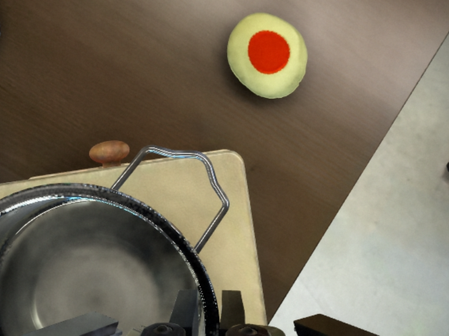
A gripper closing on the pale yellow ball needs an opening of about 5.7 cm.
